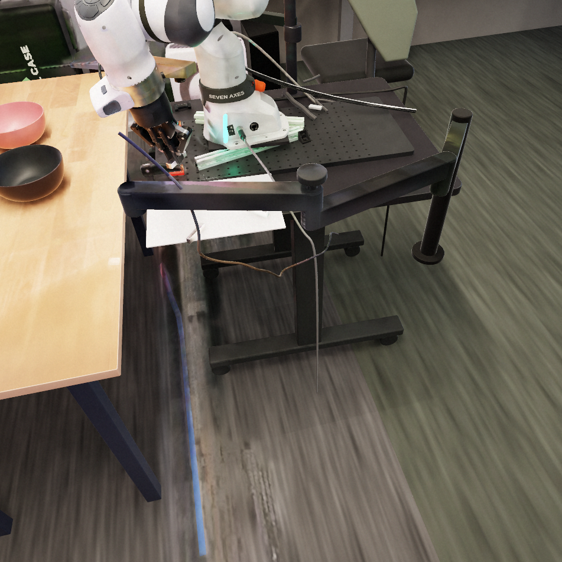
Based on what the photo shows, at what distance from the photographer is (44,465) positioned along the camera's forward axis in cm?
141.8

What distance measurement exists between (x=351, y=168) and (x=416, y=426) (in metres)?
0.809

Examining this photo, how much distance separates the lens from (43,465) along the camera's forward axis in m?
1.418

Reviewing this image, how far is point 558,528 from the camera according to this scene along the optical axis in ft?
4.077

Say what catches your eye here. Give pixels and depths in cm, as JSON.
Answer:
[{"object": "black bowl", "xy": [23, 164], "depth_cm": 113.9}]

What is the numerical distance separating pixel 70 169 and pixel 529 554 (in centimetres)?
149.7

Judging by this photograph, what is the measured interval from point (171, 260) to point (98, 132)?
77.9 cm

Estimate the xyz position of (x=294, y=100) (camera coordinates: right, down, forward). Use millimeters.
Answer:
(38, -507, 1328)

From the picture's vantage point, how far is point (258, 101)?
116.2 centimetres

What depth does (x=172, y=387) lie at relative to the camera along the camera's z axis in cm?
157.9

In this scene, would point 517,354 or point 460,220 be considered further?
point 460,220

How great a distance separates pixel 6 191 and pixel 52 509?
88.4 centimetres

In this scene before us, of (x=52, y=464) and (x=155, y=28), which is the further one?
(x=52, y=464)

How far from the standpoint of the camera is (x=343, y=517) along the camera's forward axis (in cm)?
128.3

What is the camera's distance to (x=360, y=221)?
6.945 feet

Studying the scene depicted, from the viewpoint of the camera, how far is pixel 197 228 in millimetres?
599

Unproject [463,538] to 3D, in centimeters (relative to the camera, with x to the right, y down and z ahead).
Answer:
(47.1, 66.7, 123.6)

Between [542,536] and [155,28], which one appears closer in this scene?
[155,28]
